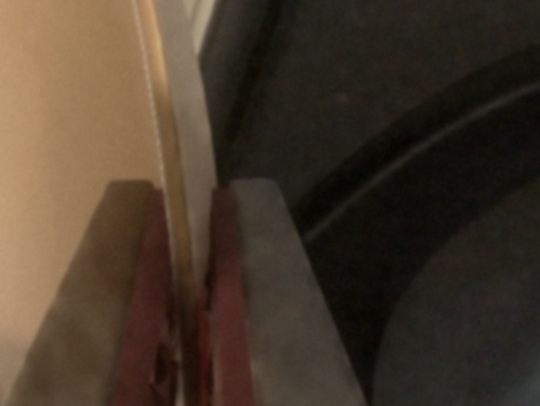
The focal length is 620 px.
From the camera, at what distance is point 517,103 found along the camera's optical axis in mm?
247

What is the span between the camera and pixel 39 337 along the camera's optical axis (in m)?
0.04

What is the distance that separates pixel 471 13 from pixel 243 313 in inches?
8.24

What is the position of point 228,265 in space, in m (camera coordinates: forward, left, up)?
(0.054, 0.004, -0.005)

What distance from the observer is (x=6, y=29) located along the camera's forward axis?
0.14 metres

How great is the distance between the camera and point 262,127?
279 millimetres

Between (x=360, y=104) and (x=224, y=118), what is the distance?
0.211 feet

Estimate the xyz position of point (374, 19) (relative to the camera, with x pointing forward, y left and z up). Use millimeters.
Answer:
(244, -41, 72)

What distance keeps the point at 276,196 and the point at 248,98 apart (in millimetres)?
217

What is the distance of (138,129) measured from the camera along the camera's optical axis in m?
0.10

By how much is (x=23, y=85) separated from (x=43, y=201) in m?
0.03

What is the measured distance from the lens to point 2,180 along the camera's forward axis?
0.518 feet

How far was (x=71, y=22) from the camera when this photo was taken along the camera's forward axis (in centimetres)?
11.5

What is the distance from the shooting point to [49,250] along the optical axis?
0.14m

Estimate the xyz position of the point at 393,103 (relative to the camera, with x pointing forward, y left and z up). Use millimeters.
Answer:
(249, -48, 40)

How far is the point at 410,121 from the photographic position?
0.25 meters
